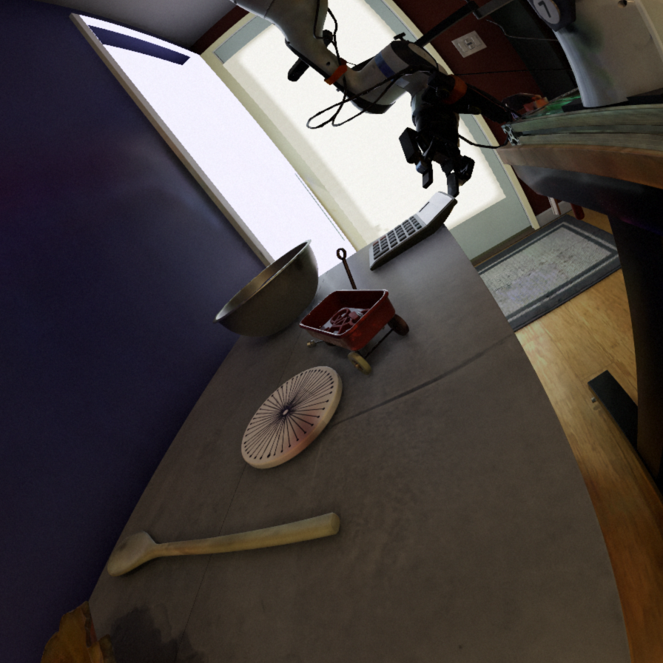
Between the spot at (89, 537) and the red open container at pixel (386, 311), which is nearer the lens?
Going with the red open container at pixel (386, 311).

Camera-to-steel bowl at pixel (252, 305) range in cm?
Estimated at 42.8 cm.

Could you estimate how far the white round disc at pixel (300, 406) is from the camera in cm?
Somewhere near 25.6 cm.

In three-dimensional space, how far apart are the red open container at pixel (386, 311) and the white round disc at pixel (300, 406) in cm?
Approximately 10.0 cm.

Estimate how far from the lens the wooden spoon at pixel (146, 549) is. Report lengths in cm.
About 21.5 cm.

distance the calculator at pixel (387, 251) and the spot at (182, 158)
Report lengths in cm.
77.0 cm or so.

